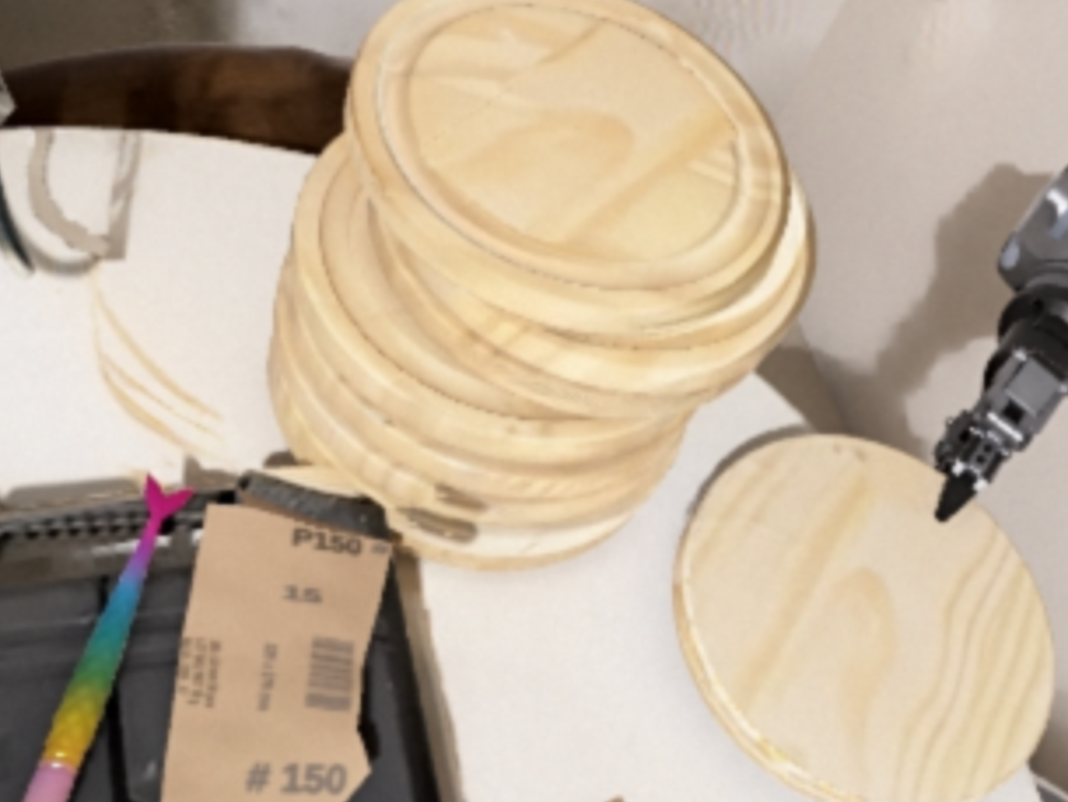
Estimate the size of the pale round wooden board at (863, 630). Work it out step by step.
Real span ~ 20.1 cm
Endpoints: (714, 481), (1009, 777)
Span in pixels = sqrt((1009 - 714)**2 + (777 - 481)**2) = 418 px
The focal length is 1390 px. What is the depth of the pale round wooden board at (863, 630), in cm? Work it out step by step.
Distance = focal length * real span / span in pixels = 1390 * 20.1 / 418 = 66.8 cm
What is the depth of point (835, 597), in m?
0.69
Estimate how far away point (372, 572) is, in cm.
58.8
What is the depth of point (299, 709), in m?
0.53
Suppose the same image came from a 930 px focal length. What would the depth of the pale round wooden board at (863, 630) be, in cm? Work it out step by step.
Distance = focal length * real span / span in pixels = 930 * 20.1 / 418 = 44.7 cm
